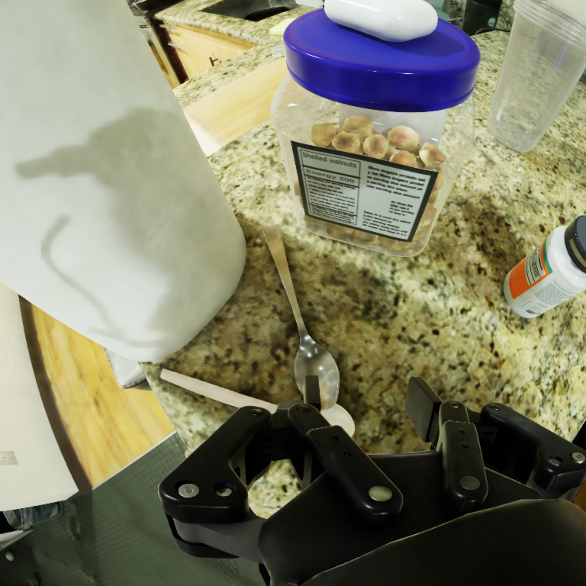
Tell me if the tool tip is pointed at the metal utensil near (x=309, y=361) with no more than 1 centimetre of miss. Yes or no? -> no
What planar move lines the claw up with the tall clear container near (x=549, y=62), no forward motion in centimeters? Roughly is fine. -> 20 centimetres right / 27 centimetres up
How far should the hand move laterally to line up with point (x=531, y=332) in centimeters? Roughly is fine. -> 17 centimetres right
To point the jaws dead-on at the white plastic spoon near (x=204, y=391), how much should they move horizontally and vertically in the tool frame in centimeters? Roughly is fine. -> 12 centimetres left / 3 centimetres down
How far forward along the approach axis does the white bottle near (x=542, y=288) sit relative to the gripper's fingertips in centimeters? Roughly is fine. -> 3 centimetres
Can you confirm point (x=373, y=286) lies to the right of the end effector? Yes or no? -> yes
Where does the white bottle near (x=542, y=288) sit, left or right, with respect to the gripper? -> right
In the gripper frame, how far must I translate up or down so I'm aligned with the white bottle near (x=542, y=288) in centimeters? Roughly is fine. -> 6 centimetres up
